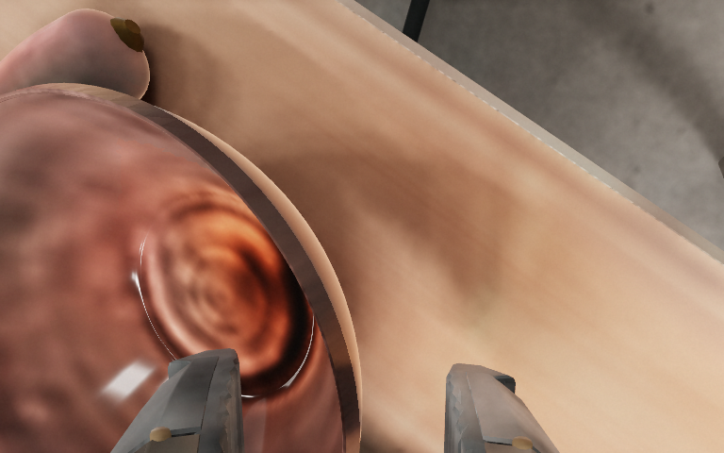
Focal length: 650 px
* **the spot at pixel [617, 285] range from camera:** 16.7 centimeters
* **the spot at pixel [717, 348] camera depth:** 16.1 centimeters
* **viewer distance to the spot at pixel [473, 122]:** 17.1 centimeters
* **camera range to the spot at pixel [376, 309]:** 19.9 centimeters
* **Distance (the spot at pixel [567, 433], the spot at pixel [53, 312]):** 16.9 centimeters
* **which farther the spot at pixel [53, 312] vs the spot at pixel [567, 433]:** The spot at pixel [53, 312]
